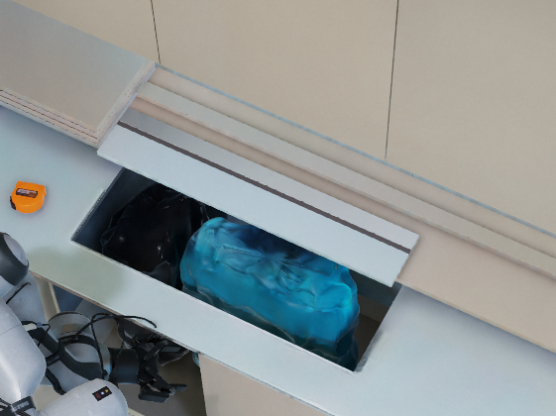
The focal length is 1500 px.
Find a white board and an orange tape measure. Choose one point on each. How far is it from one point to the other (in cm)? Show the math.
White board: pixel (136, 142), depth ~ 329.3 cm
Orange tape measure: pixel (30, 194), depth ~ 321.9 cm
Offset in the image plane ~ 24.8 cm
Depth offset = 329.3 - 321.9 = 7.4 cm
Distance = sqrt(offset in the image plane**2 + depth offset**2) = sqrt(24.8**2 + 7.4**2) = 25.9 cm
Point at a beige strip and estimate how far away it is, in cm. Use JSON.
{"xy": [540, 259], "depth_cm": 314.7}
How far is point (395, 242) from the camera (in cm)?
316.6
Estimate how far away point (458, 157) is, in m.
2.536
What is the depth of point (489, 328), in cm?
309.9
